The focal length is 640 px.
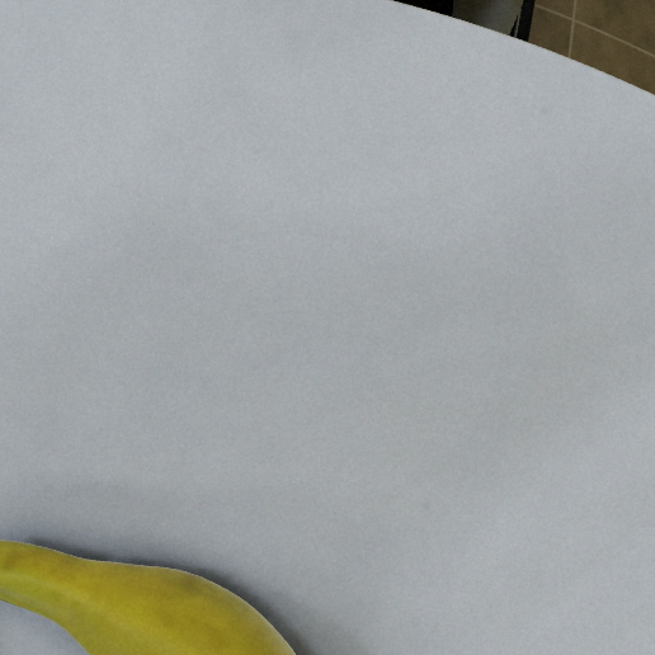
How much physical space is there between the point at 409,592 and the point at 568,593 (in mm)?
47

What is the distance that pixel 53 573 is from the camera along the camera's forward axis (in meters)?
0.121

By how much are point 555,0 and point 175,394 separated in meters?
0.990

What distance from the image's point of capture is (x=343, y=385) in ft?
0.465

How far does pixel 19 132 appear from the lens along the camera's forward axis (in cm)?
12.6

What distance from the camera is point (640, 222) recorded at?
0.146 meters

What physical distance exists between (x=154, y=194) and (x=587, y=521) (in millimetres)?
133

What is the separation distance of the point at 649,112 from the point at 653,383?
0.223ft

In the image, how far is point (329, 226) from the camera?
0.137m

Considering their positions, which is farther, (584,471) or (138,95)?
(584,471)

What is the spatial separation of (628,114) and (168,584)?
154 millimetres

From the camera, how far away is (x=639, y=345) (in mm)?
150

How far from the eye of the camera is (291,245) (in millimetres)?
136

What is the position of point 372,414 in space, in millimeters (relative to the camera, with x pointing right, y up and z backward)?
(10, -19, -143)

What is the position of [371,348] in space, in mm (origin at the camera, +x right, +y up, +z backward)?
(10, -5, -141)

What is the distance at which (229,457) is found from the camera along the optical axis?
0.461 feet

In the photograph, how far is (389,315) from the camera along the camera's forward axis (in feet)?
0.462

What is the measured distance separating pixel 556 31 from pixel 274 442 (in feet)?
3.150

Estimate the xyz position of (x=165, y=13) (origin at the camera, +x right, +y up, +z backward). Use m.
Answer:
(-0.033, 0.070, -0.127)
